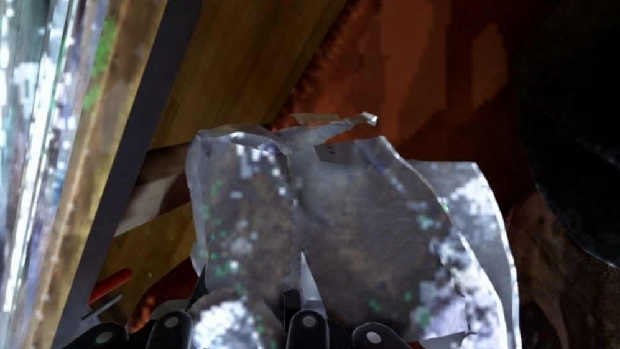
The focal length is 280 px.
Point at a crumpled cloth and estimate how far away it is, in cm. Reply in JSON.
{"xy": [384, 238], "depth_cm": 10.8}
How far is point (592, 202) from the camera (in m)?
0.14
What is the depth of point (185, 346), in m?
0.08
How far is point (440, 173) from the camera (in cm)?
13.6
